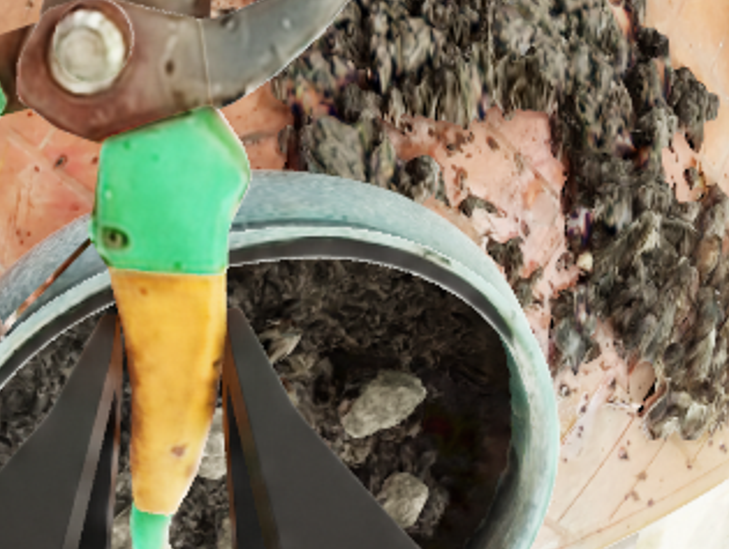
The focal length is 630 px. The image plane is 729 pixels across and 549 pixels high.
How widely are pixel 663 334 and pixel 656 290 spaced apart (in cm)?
3.3

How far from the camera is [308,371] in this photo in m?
0.247

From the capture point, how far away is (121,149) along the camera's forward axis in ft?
0.313

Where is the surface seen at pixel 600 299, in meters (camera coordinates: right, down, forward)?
(0.135, 0.018, 0.343)

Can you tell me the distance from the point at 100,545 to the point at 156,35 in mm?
93

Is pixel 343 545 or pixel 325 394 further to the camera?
pixel 325 394

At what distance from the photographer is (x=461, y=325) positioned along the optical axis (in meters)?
0.264

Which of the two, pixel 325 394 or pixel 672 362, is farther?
pixel 672 362

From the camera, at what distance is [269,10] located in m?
0.097

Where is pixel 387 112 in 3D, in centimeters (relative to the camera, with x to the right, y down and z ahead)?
(1.2, -7.2, 27.7)

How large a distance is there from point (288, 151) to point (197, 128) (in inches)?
6.75

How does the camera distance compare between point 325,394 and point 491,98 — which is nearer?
point 325,394

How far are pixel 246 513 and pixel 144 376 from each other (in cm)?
3.3

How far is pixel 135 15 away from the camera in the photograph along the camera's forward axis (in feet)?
0.296

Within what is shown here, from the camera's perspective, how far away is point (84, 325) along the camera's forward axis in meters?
0.212

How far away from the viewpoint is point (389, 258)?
0.624 ft

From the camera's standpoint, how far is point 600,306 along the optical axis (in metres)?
0.347
